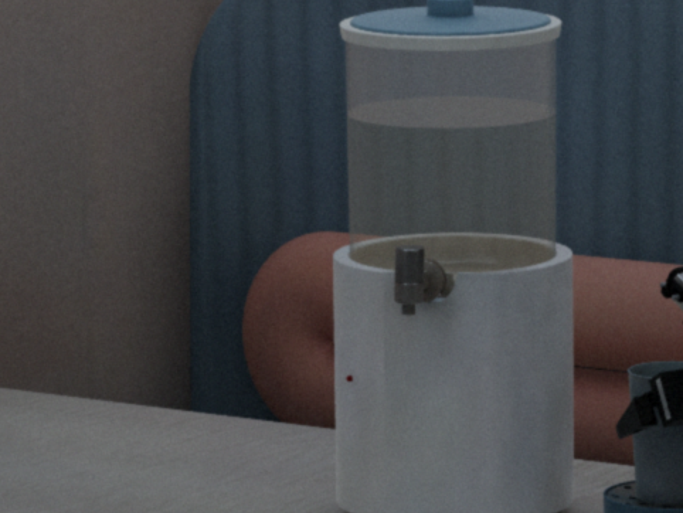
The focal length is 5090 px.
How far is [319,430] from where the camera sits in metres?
4.823

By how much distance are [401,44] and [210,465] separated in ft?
1.829

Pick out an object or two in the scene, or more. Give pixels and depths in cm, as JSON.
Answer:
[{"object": "drink dispenser", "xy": [452, 359], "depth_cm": 434.5}]

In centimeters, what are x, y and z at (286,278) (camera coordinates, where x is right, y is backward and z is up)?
(-6.0, -558.3, -2.4)

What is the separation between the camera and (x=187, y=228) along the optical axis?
5.671 meters

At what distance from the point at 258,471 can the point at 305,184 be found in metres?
0.969

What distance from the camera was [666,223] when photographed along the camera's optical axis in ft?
17.542

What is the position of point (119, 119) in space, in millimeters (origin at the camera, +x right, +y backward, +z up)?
(-241, -5542, 149)

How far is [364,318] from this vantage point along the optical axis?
435.7 cm

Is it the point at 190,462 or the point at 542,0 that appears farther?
the point at 542,0

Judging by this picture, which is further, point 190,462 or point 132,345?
point 132,345

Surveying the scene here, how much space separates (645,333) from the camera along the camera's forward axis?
535.0 cm

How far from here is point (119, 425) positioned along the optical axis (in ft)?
15.927

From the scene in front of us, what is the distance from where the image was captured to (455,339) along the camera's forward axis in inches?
170.90

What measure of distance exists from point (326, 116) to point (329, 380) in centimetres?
28.8

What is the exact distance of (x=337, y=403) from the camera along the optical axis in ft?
14.494

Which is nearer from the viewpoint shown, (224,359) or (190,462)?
(190,462)

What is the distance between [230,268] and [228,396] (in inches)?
5.68
